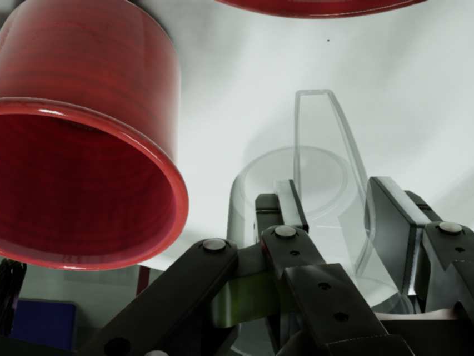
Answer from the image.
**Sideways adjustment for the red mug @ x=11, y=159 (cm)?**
12.9 centimetres to the left, more or less.

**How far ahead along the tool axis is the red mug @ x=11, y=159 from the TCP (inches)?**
Close to 1.7 inches.

